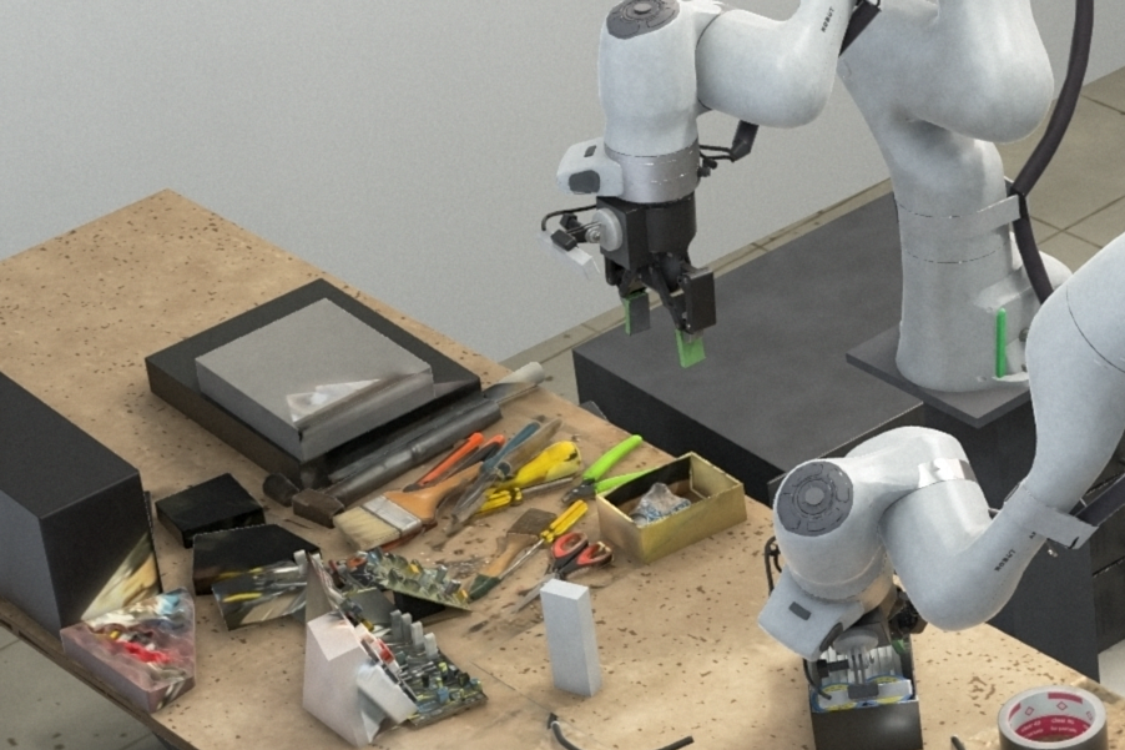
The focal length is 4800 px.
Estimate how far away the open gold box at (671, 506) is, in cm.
473.1
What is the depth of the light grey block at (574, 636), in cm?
460.0
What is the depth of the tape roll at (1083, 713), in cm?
431.1
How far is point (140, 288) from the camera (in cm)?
524.3
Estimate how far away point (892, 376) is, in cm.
488.5
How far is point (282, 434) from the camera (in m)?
4.830
